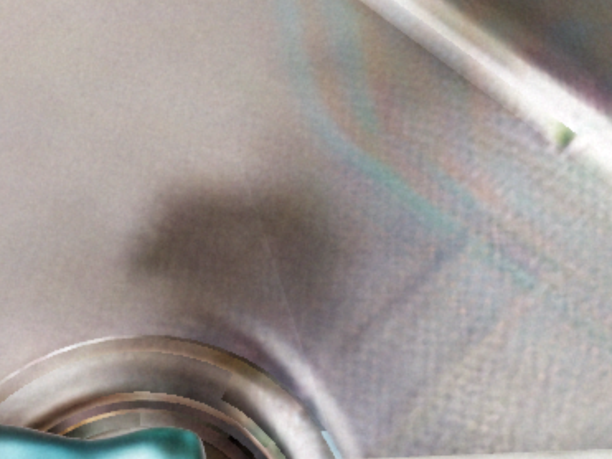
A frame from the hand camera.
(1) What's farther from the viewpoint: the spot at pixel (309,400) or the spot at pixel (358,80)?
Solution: The spot at pixel (358,80).
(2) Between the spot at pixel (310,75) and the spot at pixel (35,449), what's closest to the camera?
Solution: The spot at pixel (35,449).
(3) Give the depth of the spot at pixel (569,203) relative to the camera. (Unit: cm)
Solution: 30.8 cm.
